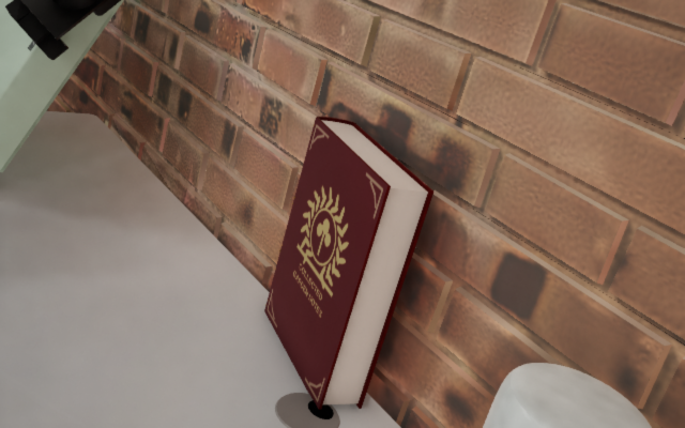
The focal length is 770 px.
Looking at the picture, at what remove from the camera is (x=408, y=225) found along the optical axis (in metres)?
0.613

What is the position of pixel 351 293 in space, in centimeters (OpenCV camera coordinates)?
(0.7, 6.4, 62.2)

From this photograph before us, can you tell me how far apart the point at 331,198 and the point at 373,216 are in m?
0.079

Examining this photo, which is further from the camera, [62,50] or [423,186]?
[62,50]

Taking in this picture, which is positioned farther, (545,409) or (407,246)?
(407,246)

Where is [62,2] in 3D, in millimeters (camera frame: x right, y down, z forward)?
(-268, -202, 740)

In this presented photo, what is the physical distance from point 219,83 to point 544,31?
472 mm

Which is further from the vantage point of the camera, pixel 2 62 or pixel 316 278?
pixel 2 62

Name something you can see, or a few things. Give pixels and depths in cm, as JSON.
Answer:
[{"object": "dark red book", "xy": [356, 193], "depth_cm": 62.8}]

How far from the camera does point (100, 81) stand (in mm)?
1244

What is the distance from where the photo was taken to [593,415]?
0.417 metres

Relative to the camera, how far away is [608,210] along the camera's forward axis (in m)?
0.536

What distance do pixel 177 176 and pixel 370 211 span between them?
502mm

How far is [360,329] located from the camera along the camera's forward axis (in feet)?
2.104

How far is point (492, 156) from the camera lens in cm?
61.3

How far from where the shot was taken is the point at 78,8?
0.753 meters

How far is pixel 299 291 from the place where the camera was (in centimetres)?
71.5

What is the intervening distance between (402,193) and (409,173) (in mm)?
40
